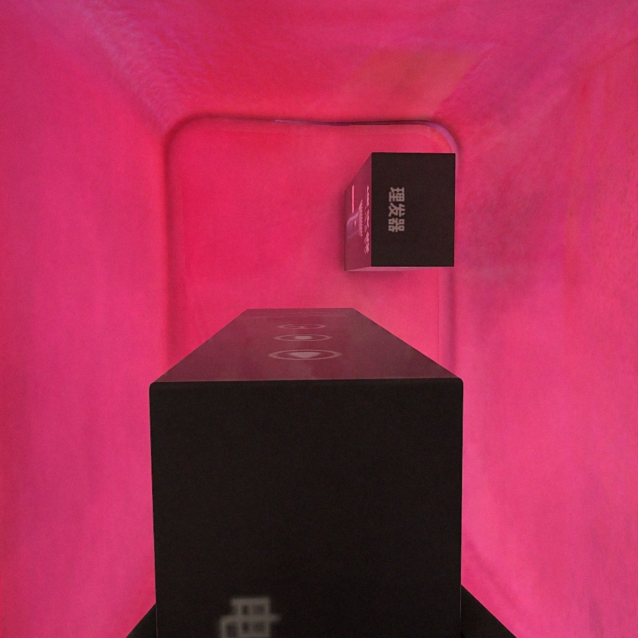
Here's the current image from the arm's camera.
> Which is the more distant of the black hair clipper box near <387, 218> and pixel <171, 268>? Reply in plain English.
Looks like pixel <171, 268>.
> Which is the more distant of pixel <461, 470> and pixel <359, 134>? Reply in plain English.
Looks like pixel <359, 134>.
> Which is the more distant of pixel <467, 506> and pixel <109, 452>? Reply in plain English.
Looks like pixel <467, 506>.
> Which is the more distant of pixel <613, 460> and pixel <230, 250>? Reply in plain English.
Looks like pixel <230, 250>.
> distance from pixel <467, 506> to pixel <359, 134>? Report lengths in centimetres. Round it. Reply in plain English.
Estimated: 39 cm.
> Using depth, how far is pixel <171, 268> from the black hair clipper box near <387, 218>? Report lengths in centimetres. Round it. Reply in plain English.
Around 26 cm.
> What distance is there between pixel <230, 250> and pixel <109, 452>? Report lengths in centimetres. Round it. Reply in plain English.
Around 23 cm, point to point.
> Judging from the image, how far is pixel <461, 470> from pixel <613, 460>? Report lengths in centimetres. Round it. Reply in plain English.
The distance is about 34 cm.
